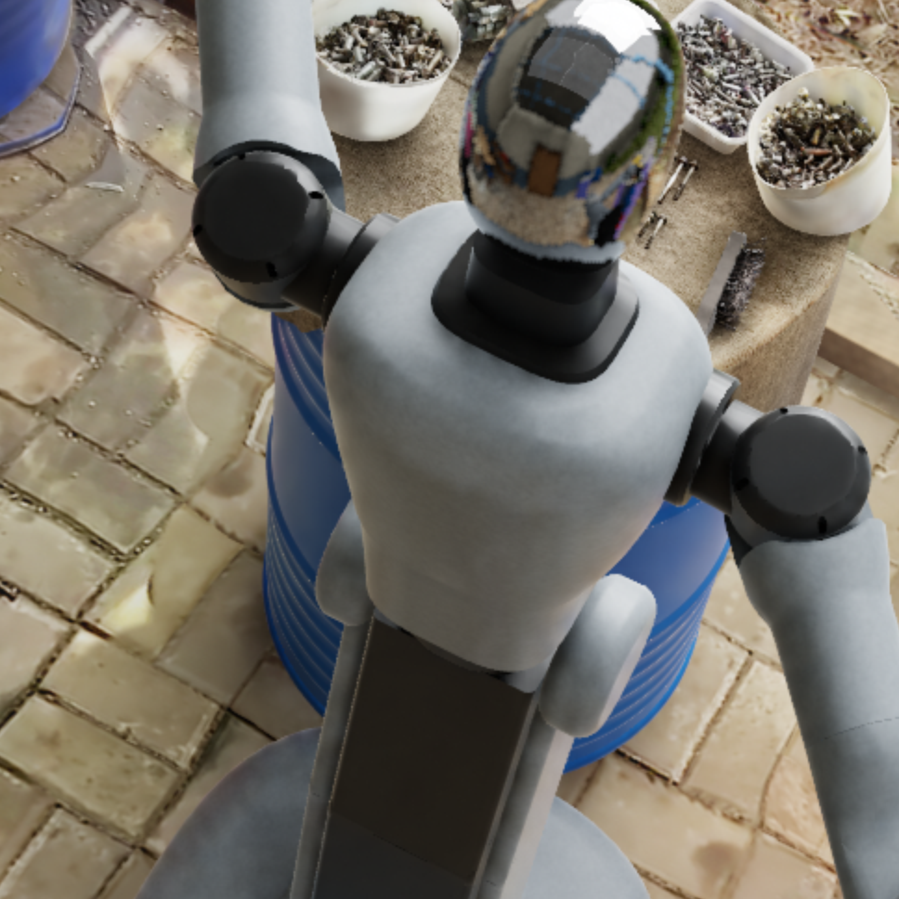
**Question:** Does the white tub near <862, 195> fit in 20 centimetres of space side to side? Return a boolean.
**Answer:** true

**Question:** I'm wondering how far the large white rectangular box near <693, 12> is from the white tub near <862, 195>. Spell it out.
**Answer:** twenty-nine centimetres

